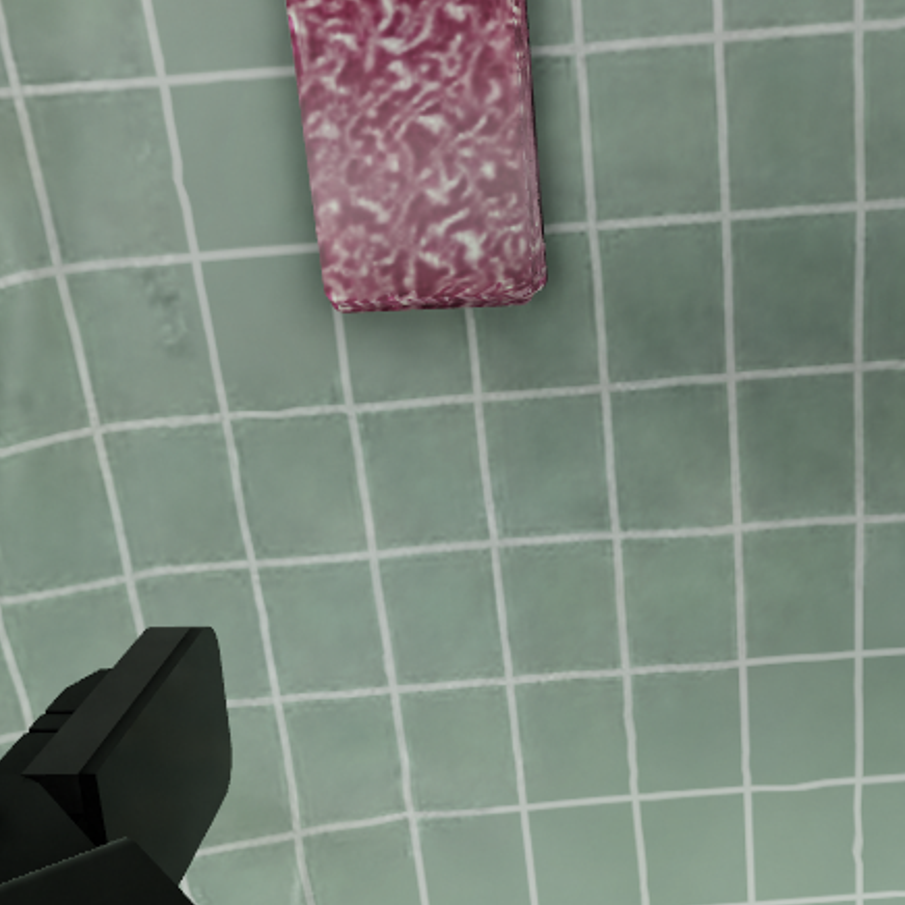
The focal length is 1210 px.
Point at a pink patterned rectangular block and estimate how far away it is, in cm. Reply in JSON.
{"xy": [436, 28], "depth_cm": 31.7}
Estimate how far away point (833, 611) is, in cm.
39.3
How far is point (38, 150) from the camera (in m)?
0.333
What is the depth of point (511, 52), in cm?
31.9
